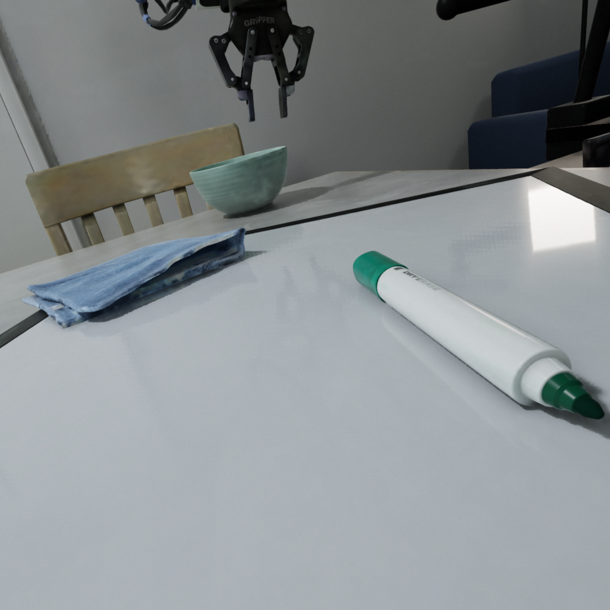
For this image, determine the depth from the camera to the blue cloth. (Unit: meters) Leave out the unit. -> 0.359
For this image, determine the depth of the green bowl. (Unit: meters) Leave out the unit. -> 0.625
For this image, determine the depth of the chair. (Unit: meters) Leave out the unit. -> 0.915
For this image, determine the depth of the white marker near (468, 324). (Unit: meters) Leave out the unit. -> 0.150
